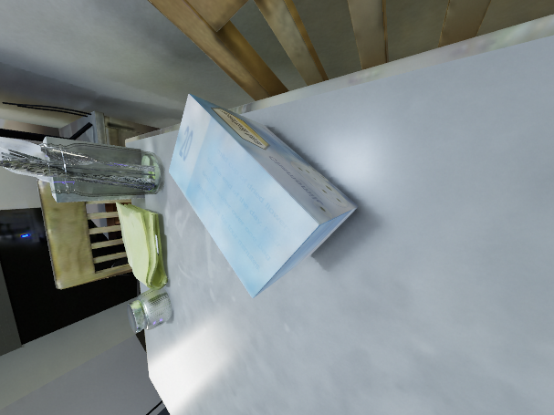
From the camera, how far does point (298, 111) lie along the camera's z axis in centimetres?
15.9

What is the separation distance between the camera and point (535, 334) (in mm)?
88

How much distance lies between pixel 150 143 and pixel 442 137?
462 mm

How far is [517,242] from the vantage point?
0.09 metres

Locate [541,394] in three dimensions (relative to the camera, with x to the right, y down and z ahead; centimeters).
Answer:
(14.7, 10.4, 8.9)

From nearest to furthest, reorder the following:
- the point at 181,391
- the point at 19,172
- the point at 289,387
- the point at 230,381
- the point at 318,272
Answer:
the point at 318,272
the point at 289,387
the point at 230,381
the point at 19,172
the point at 181,391

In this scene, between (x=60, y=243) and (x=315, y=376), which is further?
(x=60, y=243)

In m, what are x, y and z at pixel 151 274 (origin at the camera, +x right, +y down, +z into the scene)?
(-0.257, 0.140, 0.367)

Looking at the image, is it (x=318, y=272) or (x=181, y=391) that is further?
(x=181, y=391)

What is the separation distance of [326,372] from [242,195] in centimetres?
20.0

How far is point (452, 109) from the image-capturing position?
0.10 metres

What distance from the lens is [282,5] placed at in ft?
0.44

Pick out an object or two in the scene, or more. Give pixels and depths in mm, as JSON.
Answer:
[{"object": "silver round jar", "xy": [157, 303], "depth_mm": 378}, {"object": "yellow green cloth", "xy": [144, 236], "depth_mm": 370}, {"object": "chair", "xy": [74, 246], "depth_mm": 704}, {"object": "light blue tea box", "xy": [252, 179], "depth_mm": 94}, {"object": "clear glass jar", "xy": [115, 178], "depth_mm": 286}]

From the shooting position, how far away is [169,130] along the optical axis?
31.4 centimetres

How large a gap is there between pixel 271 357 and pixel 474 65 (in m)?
0.32

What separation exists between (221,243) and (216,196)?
3.2 cm

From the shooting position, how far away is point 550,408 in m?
0.09

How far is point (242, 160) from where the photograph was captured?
97 millimetres
